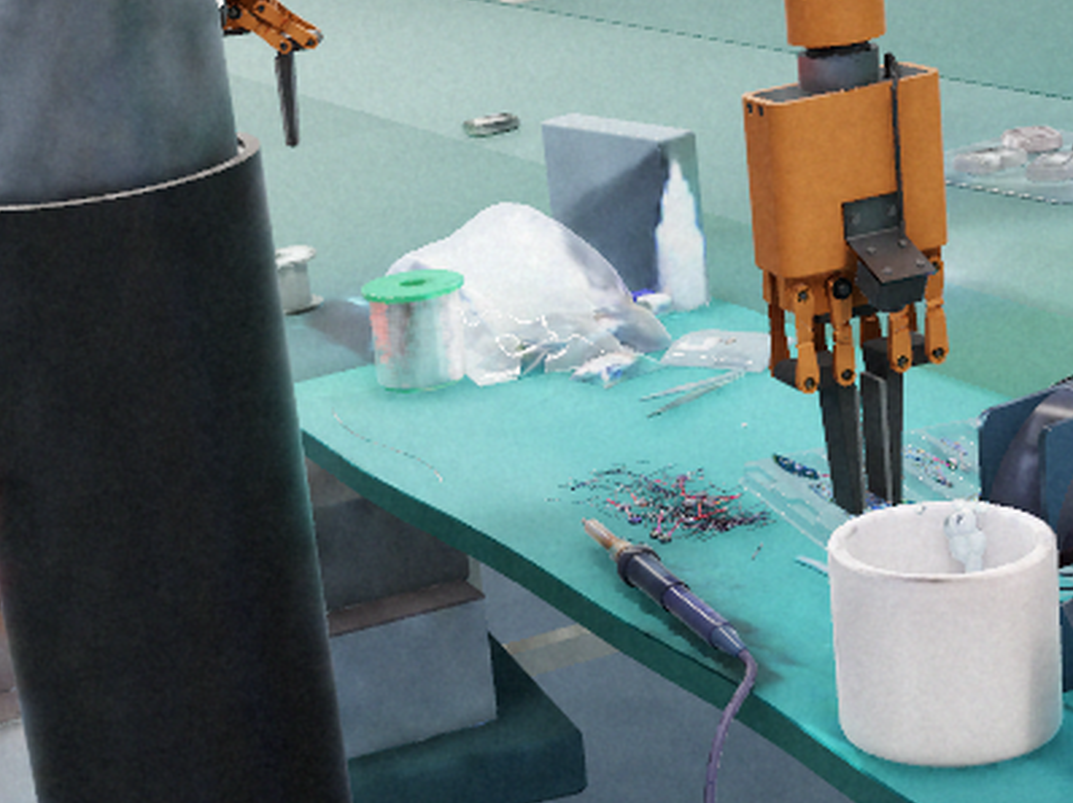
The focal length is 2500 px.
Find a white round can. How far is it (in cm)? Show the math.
Location: (990, 666)
Endpoints: (833, 640), (1058, 626)
Size in the image = sqrt((1058 - 833)^2 + (640 - 626)^2) = 225 px
Actual size: about 8.6 cm
Distance = focal length * actual size / size in the image = 2500 * 8.6 / 225 = 95.6 cm
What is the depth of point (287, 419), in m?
1.162
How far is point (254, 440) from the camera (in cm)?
114.0
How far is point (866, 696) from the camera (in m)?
0.992
